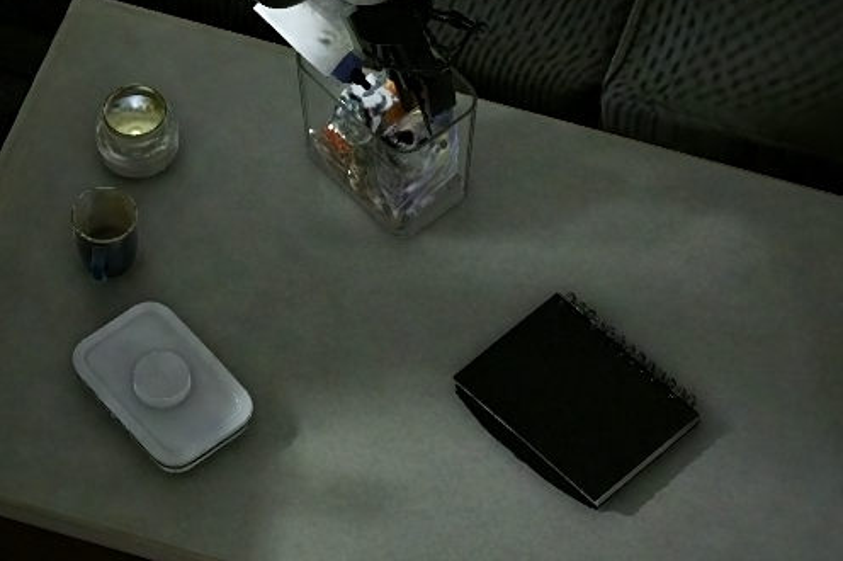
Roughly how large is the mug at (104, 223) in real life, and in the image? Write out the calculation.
True size ~ 8.5 cm
Edge pixels: (102, 187), (108, 278)
Size in pixels = sqrt((108 - 102)**2 + (278 - 187)**2) = 91 px
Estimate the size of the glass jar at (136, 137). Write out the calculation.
True size ~ 8.7 cm
Edge pixels: (136, 83), (136, 176)
Size in pixels = 176 - 83 = 93 px
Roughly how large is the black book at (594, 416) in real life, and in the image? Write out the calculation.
True size ~ 18.2 cm
Edge pixels: (503, 336), (649, 465)
Size in pixels = sqrt((649 - 503)**2 + (465 - 336)**2) = 195 px
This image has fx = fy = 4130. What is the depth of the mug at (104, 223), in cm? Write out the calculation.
Depth = focal length * true size / size in pixels = 4130 * 8.5 / 91 = 385.8 cm
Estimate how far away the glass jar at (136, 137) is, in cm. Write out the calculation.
Depth = focal length * true size / size in pixels = 4130 * 8.7 / 93 = 386.4 cm
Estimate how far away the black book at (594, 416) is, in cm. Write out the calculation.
Depth = focal length * true size / size in pixels = 4130 * 18.2 / 195 = 385.5 cm
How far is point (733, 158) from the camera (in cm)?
401.5
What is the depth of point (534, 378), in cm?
371.8
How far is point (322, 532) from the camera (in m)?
3.66
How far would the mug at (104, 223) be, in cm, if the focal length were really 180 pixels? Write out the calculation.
Depth = focal length * true size / size in pixels = 180 * 8.5 / 91 = 16.8 cm
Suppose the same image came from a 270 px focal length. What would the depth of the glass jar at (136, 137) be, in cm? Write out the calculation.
Depth = focal length * true size / size in pixels = 270 * 8.7 / 93 = 25.3 cm
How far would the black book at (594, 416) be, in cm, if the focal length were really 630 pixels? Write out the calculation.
Depth = focal length * true size / size in pixels = 630 * 18.2 / 195 = 58.8 cm
